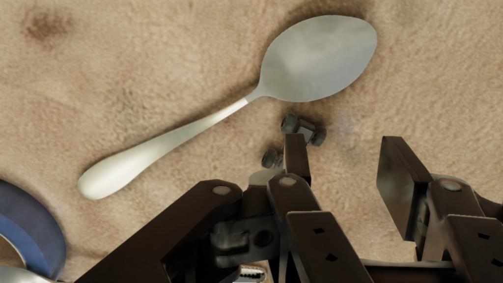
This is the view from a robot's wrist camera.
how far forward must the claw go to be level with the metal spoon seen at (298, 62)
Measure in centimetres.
9.0
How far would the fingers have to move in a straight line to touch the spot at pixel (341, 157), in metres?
0.104
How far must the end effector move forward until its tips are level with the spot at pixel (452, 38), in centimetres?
9.0
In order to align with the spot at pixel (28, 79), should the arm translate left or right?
left
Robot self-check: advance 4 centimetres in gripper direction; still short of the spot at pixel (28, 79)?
yep
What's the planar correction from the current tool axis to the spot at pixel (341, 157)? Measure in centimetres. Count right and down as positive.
[1.9, 4.2]
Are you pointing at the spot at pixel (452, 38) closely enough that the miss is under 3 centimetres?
nope
